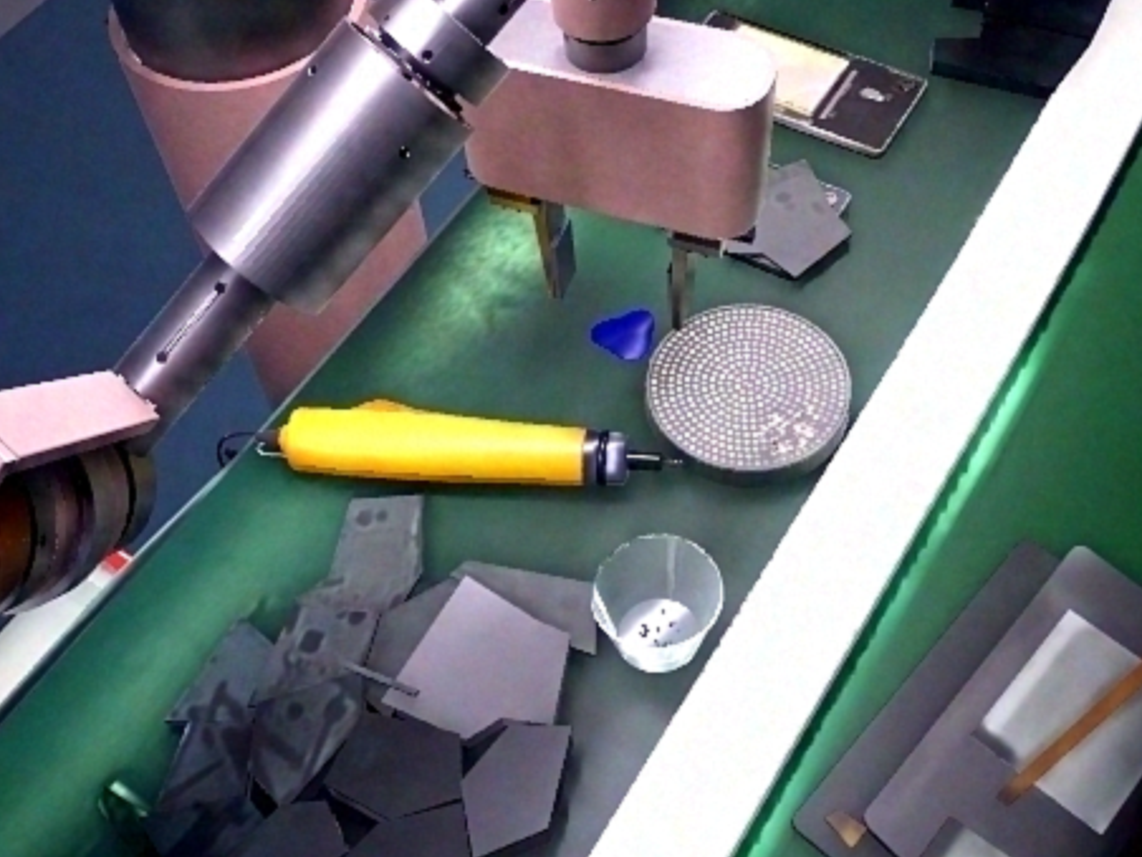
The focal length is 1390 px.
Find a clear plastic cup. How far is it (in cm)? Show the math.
Pixel: (665, 577)
Edges: (611, 552), (700, 641)
Span in pixels = sqrt((700 - 611)^2 + (641 - 552)^2) = 126 px
True span ≈ 6.2 cm
Depth = focal length * true span / span in pixels = 1390 * 6.2 / 126 = 68.4 cm
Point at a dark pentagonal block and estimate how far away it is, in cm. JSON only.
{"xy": [420, 845], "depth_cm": 64.1}
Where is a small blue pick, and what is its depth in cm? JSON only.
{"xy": [635, 324], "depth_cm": 83.0}
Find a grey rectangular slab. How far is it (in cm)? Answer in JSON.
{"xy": [1029, 800], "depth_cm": 65.2}
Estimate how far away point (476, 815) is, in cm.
64.5
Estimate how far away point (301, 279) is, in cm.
48.3
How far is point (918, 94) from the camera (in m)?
0.917
